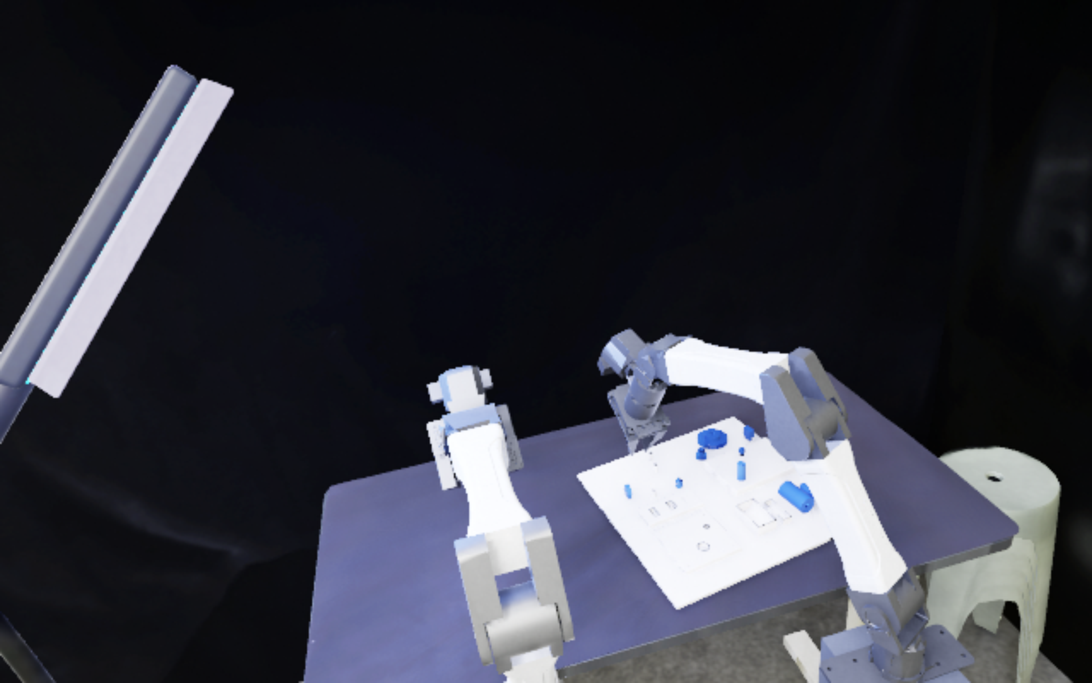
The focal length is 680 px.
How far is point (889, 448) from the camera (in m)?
1.359
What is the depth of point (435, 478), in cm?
146.3
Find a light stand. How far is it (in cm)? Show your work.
Position in the image: (168, 115)
Endpoints: (68, 238), (129, 273)
Apparent span = √((129 − 68)² + (273 − 238)²) = 70 px
Actual span ≈ 7.3 cm
Distance = focal length × actual span / apparent span = 680 × 7.3 / 70 = 70.9 cm
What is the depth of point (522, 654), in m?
0.674
